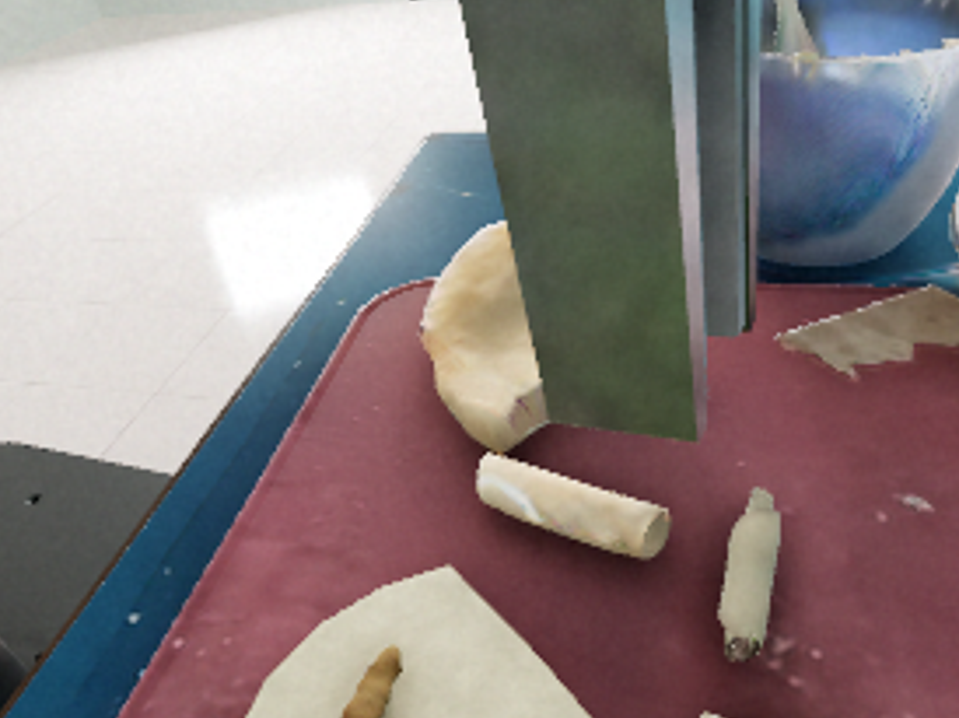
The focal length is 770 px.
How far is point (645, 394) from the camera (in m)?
0.09
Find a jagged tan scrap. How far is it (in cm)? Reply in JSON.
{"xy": [880, 320], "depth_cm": 22.3}
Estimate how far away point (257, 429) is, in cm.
22.4
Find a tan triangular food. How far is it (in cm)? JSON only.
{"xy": [512, 425], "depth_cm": 19.3}
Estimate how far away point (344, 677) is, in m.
0.15
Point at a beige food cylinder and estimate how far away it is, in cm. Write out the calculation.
Location: (586, 506)
Opposite edges: (479, 479), (667, 539)
Apparent span = √((667 - 479)² + (539 - 479)²) = 197 px
True span ≈ 4.4 cm
Depth = focal length · true span / apparent span = 770 · 4.4 / 197 = 17.2 cm
